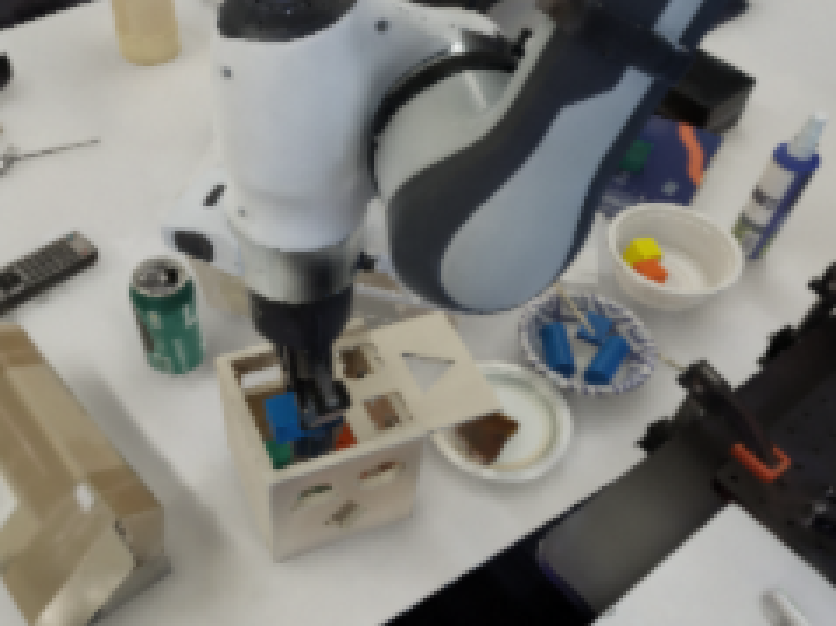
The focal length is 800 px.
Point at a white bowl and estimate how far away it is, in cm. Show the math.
Position in the image: (683, 239)
Endpoints: (616, 279), (720, 227)
Size in pixels = sqrt((720 - 616)**2 + (279 - 227)**2) = 116 px
True size ~ 14.1 cm
Depth = focal length * true size / size in pixels = 800 * 14.1 / 116 = 97.2 cm
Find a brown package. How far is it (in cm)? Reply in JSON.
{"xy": [33, 473], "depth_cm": 66.9}
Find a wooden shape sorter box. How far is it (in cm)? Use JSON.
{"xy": [299, 526], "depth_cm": 69.5}
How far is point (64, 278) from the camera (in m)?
0.924
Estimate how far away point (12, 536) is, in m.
0.668
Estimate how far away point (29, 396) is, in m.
0.687
